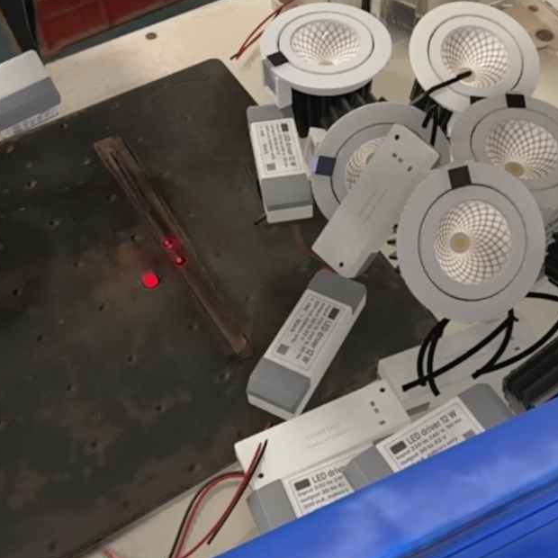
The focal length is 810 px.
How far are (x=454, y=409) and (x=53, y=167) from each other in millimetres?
328

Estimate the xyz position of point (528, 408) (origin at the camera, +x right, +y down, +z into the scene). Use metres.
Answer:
(0.127, 0.066, 0.400)

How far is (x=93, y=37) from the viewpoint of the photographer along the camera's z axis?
6.246 ft

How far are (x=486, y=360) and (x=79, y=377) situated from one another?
234mm

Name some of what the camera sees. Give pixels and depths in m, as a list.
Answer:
- white driver box [5,95]: 0.356 m

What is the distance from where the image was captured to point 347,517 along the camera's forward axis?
0.204 m

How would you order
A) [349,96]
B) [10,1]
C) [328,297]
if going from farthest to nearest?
[349,96] > [328,297] > [10,1]

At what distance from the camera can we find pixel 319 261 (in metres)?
0.514

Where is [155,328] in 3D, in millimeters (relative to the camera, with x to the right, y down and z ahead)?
(-74, 30, 491)

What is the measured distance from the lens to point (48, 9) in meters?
1.814

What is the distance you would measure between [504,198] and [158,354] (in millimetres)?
218

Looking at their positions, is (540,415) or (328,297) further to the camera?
(328,297)

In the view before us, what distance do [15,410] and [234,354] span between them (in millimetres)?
126

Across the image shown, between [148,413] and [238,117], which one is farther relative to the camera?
[238,117]

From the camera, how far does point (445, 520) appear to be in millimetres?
201

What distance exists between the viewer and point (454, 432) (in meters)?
0.400

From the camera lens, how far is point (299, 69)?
0.531 metres

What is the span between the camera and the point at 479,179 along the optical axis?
0.437 metres
